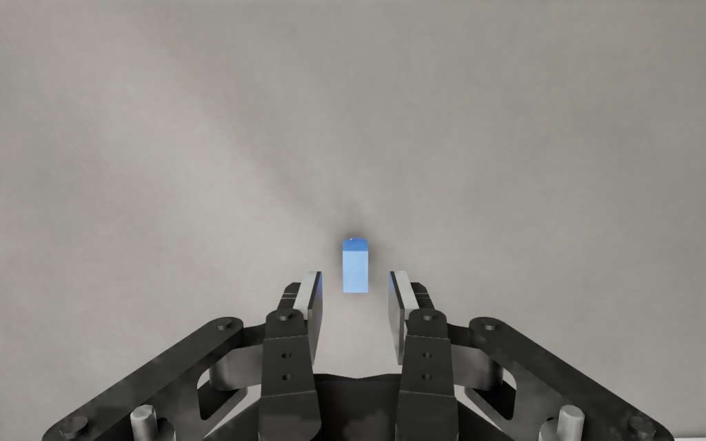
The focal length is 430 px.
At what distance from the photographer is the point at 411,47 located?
0.202 metres

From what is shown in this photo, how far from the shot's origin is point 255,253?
0.755ft

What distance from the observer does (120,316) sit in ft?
0.788

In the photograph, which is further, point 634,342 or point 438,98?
point 634,342

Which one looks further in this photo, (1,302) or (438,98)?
(1,302)

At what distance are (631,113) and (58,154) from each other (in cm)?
28.3

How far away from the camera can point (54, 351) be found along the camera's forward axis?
24.6 centimetres

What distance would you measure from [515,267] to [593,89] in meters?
0.095

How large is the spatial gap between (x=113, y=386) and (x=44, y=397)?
0.204 meters

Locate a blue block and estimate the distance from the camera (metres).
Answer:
(351, 279), 0.205 metres

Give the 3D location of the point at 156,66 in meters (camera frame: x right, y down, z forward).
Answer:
(-0.093, -0.073, 0.204)

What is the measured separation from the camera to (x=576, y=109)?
0.210m

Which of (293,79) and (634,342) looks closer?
(293,79)

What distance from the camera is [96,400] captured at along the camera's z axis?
0.101m

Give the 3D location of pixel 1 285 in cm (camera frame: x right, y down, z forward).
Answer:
(-19.2, 3.5, 23.5)

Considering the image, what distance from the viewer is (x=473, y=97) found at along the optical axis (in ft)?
0.683

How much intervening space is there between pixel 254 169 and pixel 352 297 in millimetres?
86

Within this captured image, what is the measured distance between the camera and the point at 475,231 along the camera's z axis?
22.7 cm
